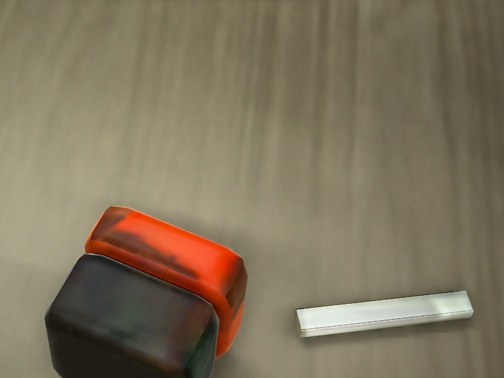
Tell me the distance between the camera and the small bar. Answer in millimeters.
371
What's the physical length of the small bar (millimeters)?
60
